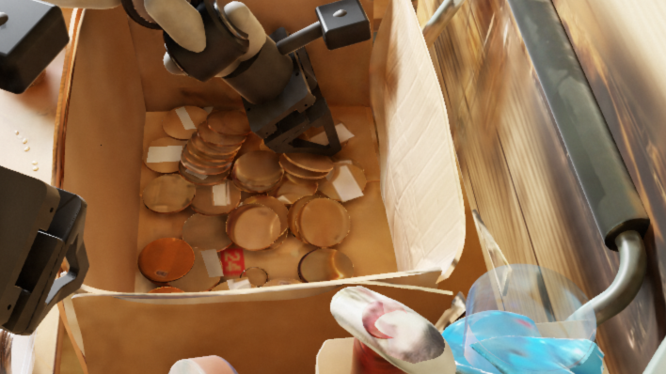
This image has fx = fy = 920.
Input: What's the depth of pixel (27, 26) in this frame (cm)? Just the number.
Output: 40.2
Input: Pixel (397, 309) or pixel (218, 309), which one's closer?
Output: pixel (397, 309)
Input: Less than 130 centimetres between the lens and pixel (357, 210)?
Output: Yes.
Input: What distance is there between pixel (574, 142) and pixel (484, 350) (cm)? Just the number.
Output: 27.9
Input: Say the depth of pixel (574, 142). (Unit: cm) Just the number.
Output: 68.3
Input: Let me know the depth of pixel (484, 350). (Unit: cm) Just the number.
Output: 45.1
